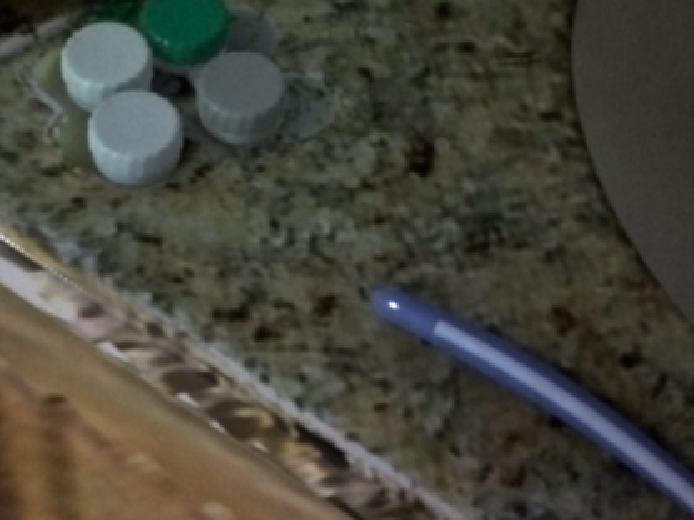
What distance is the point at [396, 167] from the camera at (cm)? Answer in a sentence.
The distance between the lens and the point at [396, 167] is 64.4 cm.
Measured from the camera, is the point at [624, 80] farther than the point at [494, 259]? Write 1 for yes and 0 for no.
1
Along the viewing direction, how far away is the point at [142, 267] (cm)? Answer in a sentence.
The estimated depth of the point at [142, 267] from the camera is 61.3 cm.
